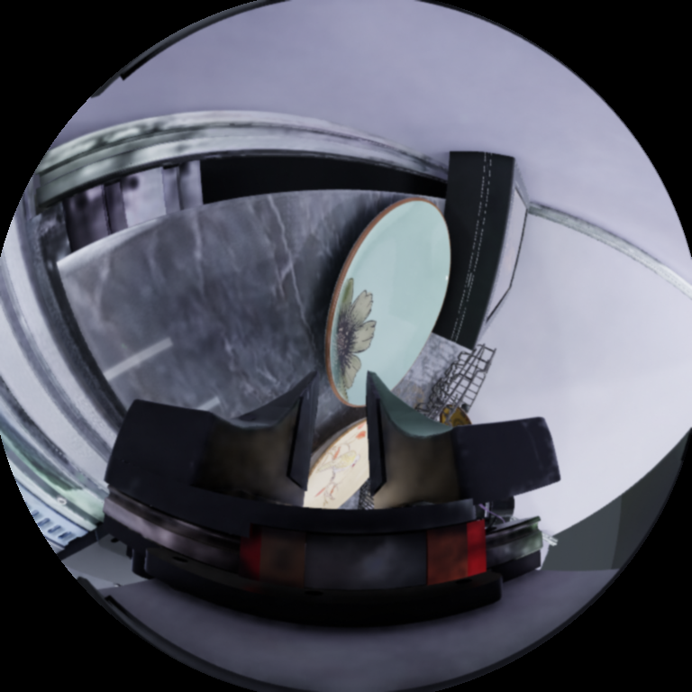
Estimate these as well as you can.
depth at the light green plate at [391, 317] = 9.3 inches.
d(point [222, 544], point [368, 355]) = 8.3 inches.
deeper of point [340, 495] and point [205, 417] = Point [340, 495].
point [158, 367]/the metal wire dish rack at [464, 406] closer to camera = Point [158, 367].
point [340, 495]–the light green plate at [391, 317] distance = 11.2 inches.
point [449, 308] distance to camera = 11.7 inches.
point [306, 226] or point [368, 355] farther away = Point [368, 355].
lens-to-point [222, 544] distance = 1.0 inches.
